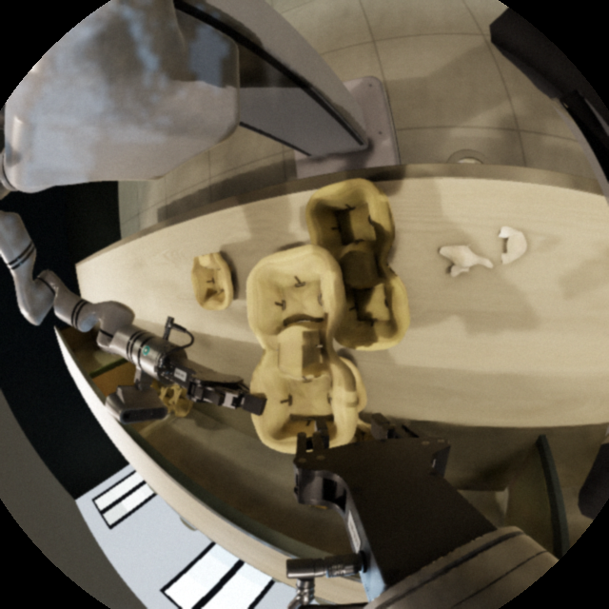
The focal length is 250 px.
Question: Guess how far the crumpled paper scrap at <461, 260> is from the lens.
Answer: Measured from the camera, the crumpled paper scrap at <461, 260> is 26.8 centimeters away.

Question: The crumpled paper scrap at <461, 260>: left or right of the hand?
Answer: Aligning the TCP with the crumpled paper scrap at <461, 260> requires a shift to the right.

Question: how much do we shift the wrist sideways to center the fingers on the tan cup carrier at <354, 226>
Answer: Lining my fingers up with the tan cup carrier at <354, 226> takes a sideways move of 3.9 centimeters right.

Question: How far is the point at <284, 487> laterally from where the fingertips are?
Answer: Laterally, the point at <284, 487> lies away from the gripper tips by 6.3 centimeters left.

